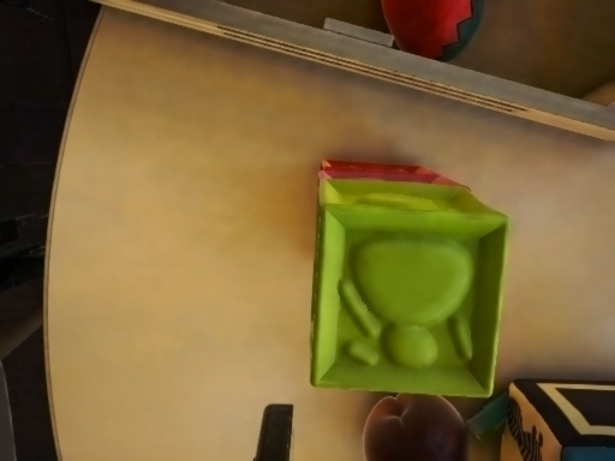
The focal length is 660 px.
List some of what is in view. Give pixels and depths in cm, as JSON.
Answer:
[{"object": "red block", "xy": [395, 169], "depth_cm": 33.0}, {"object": "yellow green block", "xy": [417, 330], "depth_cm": 19.5}]

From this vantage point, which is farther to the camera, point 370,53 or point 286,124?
point 286,124

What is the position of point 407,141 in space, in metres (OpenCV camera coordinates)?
(0.052, -0.047, 0.346)

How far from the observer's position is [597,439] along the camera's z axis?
0.945ft

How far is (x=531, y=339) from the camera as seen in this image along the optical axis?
1.186 ft

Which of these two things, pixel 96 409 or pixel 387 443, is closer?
pixel 387 443

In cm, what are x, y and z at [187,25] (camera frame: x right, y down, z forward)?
(-5.9, -10.2, 33.0)

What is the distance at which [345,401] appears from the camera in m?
0.368

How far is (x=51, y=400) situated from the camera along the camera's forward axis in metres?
0.370

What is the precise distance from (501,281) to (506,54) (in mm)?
182

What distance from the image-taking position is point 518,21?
33.0 centimetres

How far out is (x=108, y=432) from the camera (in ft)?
1.223

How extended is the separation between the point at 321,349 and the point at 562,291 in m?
0.211

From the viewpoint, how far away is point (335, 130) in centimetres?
34.5

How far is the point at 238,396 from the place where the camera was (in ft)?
1.209

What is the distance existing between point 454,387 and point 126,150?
224 millimetres

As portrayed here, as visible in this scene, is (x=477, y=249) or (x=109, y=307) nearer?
(x=477, y=249)
